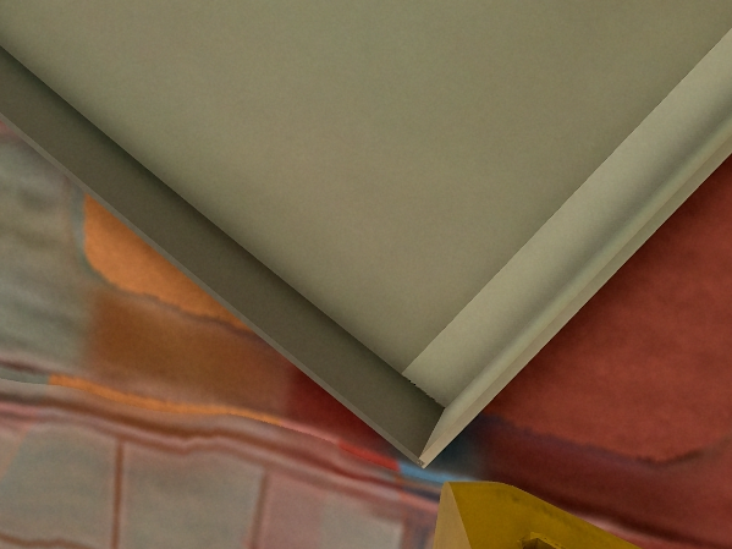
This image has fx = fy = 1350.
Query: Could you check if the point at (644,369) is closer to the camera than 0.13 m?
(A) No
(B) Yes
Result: (A) No
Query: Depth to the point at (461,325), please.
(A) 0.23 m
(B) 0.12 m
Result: (A) 0.23 m
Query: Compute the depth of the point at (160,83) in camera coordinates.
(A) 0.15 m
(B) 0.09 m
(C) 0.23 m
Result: (C) 0.23 m
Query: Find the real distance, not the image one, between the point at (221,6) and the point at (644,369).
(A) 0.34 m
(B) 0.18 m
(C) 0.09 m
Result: (C) 0.09 m
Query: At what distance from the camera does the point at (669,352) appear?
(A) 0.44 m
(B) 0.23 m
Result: (B) 0.23 m
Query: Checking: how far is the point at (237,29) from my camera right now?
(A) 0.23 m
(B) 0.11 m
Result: (A) 0.23 m
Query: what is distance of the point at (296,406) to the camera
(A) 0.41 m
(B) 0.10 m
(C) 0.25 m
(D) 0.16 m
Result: (C) 0.25 m
